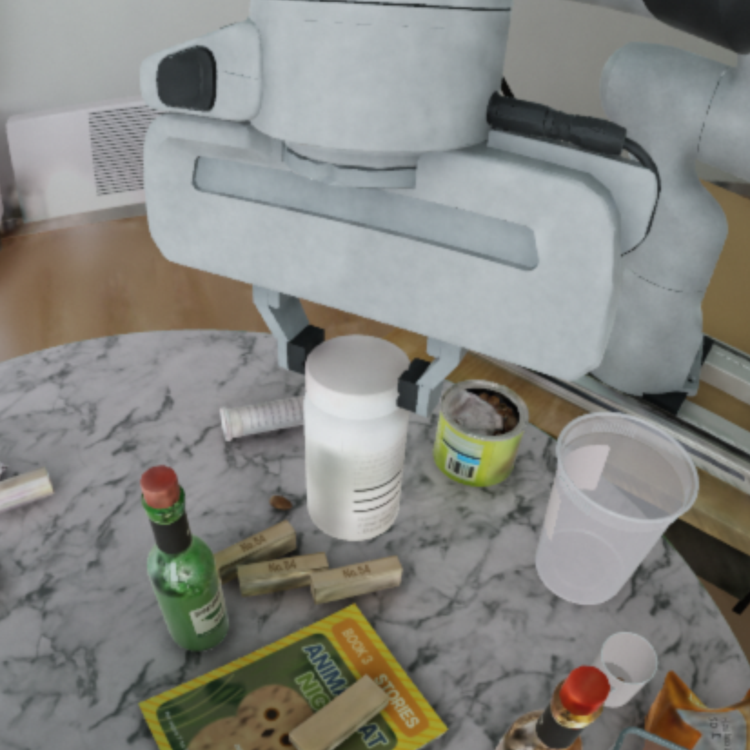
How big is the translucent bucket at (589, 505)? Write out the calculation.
Real size ≈ 16.2 cm
Opposite edges: (537, 573), (660, 428)
Size in pixels = √((660 − 537)² + (573 − 428)²) = 190 px
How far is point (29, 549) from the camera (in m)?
0.513
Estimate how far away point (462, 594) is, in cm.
55.1
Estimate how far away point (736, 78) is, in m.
0.532
